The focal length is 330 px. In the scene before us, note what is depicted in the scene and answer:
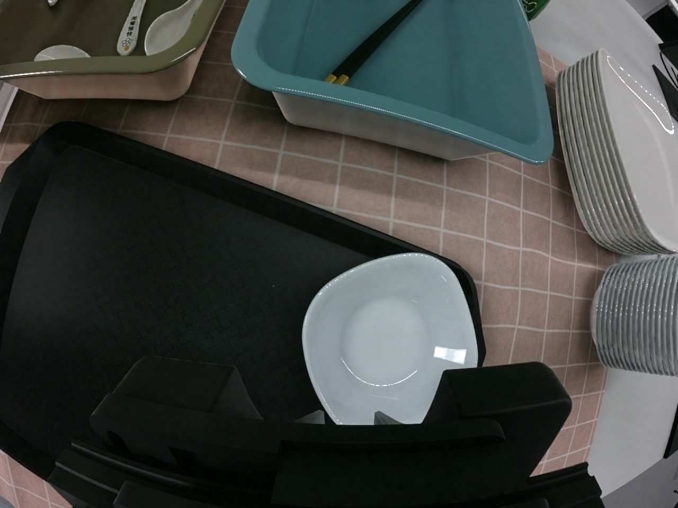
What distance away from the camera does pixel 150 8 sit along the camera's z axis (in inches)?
8.90

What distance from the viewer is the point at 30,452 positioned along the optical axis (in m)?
0.156

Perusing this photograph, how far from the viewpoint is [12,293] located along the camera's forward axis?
6.99 inches

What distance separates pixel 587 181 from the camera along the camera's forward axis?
276 millimetres

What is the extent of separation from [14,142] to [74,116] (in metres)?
0.076

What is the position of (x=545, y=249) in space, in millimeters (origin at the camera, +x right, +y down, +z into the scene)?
(216, -5, 297)

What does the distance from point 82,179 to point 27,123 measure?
10.7cm

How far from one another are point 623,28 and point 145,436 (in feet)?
3.597

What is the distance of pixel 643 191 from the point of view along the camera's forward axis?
25.5cm

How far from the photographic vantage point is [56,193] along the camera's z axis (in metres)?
0.196

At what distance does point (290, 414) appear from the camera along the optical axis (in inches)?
8.77

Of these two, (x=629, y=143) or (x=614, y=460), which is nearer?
(x=629, y=143)

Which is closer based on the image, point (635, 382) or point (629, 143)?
point (629, 143)

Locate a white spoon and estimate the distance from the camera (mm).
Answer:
[133, 23], 216 mm

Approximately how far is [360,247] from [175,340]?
0.153m

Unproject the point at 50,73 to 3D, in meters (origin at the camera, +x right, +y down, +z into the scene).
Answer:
(-0.180, -0.113, 0.126)

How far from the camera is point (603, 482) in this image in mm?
306
